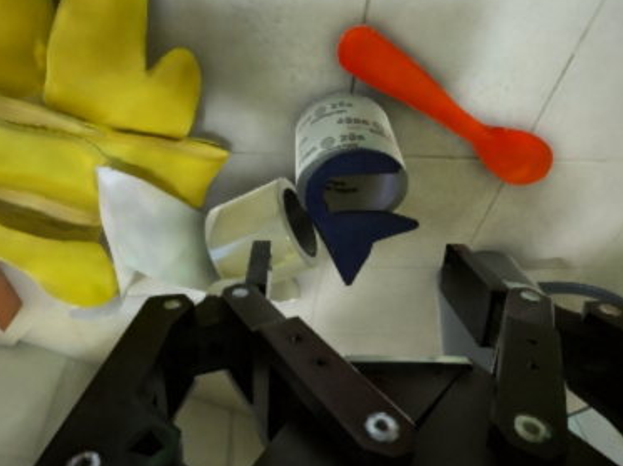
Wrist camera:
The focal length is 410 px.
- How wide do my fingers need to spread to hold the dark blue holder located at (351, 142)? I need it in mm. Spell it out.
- Fifty-two millimetres.
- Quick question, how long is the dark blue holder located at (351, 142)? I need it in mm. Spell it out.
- Eighty millimetres.
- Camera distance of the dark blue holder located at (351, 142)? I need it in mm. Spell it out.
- One hundred eighty-one millimetres.
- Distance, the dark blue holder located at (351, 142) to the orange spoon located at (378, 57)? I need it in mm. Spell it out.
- Forty-nine millimetres.
